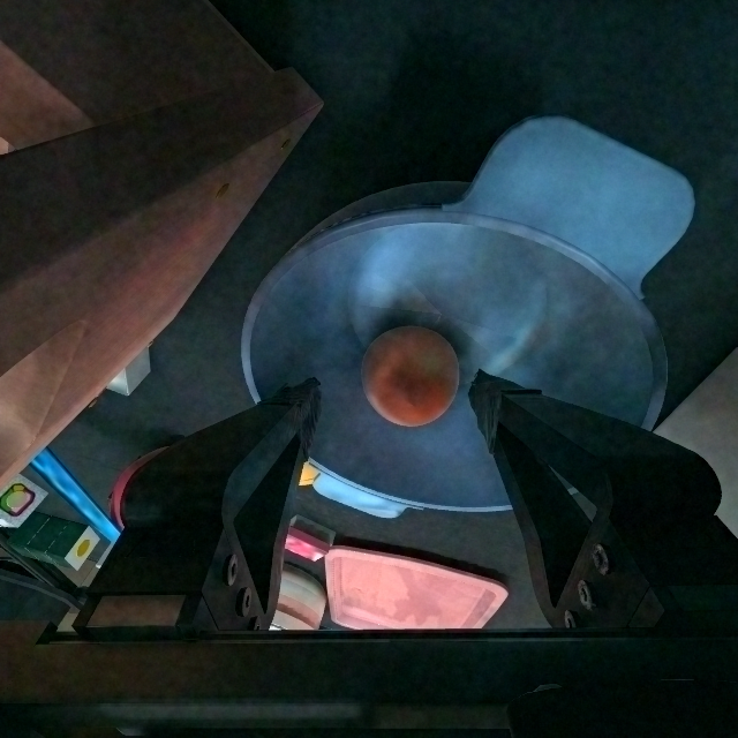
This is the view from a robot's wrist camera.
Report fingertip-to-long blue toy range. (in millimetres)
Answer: 208 mm.
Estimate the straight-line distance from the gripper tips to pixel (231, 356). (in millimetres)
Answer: 99 mm.
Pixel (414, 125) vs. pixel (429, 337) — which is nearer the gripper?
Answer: Pixel (429, 337).
